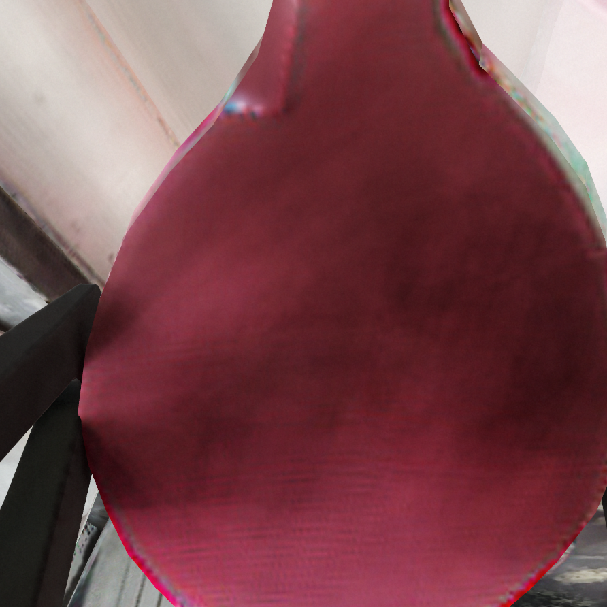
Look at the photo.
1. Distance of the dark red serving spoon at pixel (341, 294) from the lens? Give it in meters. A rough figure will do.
Approx. 0.10 metres.
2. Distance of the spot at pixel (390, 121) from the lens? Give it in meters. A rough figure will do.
Approx. 0.09 metres.
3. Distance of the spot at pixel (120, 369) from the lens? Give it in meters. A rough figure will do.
Approx. 0.11 metres.
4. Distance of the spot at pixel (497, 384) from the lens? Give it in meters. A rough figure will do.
Approx. 0.10 metres.
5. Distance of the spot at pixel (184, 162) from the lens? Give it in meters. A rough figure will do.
Approx. 0.10 metres.
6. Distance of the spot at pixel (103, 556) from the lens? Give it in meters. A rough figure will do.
Approx. 0.37 metres.
